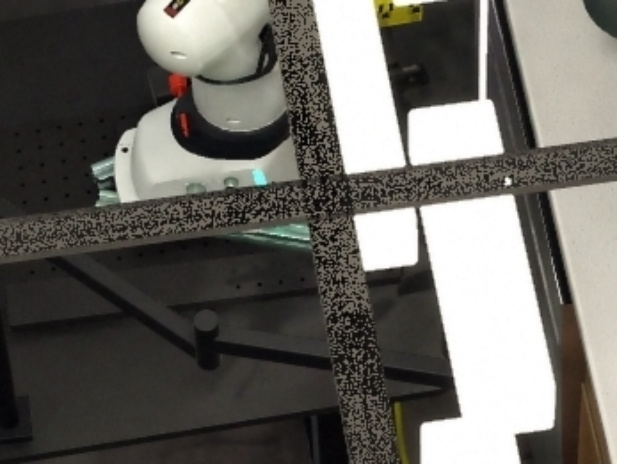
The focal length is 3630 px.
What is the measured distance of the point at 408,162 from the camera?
4264 millimetres

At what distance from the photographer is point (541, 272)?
430.3 cm

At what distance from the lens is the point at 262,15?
391.1 cm

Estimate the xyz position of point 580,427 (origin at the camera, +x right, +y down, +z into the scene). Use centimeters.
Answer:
(32.3, 23.3, 431.9)

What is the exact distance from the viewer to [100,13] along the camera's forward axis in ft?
14.519

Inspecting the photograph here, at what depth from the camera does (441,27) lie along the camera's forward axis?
5.410 meters

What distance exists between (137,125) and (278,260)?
240 mm

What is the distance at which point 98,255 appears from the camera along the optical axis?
13.769 ft

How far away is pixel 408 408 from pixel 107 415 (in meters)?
0.998

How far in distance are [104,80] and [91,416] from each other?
47.7 centimetres

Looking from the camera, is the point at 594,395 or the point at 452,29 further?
the point at 452,29

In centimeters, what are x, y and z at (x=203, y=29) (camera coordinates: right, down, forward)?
(-11.1, -21.5, 386.2)

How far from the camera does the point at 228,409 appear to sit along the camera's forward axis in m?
4.082

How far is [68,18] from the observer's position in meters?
4.424

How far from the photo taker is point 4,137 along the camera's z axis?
430.4cm

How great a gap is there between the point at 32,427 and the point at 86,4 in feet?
4.853

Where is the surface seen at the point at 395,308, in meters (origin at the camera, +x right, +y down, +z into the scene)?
(0.099, 0.087, 4.146)

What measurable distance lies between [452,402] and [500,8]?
0.811 meters

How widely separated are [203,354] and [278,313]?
591 millimetres

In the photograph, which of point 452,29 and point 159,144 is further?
point 452,29
